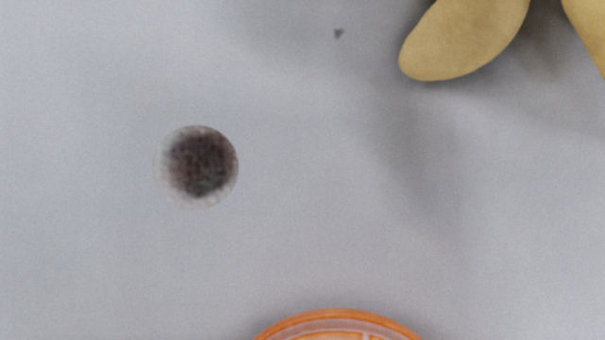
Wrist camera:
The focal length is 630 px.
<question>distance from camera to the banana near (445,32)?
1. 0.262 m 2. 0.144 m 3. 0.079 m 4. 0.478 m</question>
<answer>2</answer>
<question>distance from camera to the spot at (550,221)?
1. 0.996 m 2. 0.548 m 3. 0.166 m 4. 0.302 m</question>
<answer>3</answer>
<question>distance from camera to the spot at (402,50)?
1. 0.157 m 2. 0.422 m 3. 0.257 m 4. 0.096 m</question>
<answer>1</answer>
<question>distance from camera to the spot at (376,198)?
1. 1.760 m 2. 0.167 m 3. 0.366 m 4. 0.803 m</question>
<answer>2</answer>
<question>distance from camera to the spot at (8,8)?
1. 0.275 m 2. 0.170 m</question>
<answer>2</answer>
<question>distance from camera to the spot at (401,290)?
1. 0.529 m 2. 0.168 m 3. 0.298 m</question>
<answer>2</answer>
